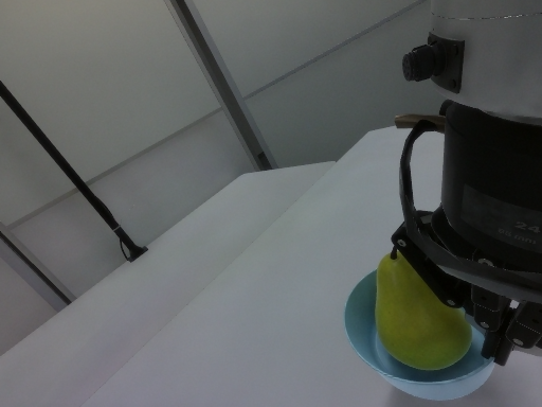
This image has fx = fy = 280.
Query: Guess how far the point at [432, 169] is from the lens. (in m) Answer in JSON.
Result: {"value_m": 0.59}
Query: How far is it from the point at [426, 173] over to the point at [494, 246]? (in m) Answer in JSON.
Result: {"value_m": 0.55}
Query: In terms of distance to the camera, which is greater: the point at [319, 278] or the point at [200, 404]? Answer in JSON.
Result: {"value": "point at [319, 278]"}
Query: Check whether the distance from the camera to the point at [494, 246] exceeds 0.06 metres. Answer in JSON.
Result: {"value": true}
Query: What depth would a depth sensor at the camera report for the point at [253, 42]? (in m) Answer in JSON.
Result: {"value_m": 1.27}
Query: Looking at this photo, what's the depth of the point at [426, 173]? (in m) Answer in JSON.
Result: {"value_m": 0.59}
